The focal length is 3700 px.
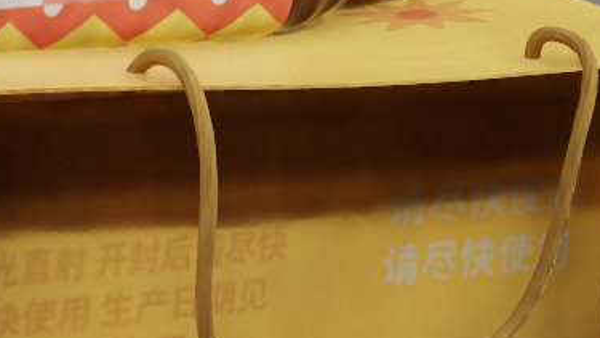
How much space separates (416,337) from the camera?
0.935 m

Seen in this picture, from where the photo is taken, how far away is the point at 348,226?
91.4 centimetres

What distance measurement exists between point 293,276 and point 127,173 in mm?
59

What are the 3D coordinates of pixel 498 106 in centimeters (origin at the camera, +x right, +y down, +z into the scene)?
(5.0, -1.6, 93.1)

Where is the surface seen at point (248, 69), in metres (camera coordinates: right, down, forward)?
(-0.012, -0.023, 0.875)

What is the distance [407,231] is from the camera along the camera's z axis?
92.5 centimetres

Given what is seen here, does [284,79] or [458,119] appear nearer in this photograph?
[284,79]

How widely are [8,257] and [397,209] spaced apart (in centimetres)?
11.1

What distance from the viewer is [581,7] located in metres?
0.976

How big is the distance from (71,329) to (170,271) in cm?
2.9

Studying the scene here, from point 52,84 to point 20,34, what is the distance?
0.053m

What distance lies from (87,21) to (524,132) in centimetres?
12.1

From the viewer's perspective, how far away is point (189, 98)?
837 millimetres

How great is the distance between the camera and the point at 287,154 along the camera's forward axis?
2.944 feet

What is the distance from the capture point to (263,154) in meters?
0.893

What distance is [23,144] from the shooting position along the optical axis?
853 mm

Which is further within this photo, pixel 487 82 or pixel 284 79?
pixel 487 82

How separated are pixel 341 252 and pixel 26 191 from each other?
0.310ft

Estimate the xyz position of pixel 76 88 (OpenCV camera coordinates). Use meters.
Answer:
(-0.050, -0.018, 0.824)

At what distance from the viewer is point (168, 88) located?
83.8 cm
